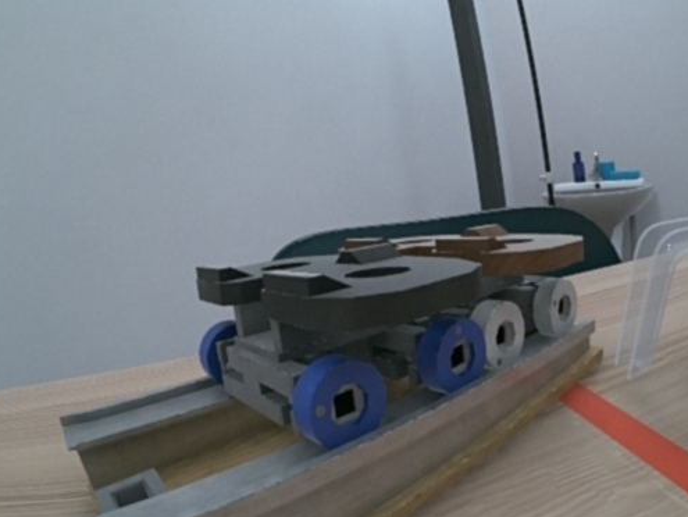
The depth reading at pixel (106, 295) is 99.8 cm.
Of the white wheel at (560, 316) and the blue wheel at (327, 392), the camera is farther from the white wheel.
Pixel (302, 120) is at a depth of 143.5 cm.
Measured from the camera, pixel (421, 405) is 18.6 cm away.
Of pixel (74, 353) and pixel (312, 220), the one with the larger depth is pixel (312, 220).
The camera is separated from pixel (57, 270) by 91.6 cm.
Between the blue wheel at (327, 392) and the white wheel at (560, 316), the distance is 15.6 cm.
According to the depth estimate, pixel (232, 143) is 125.4 cm from the camera.
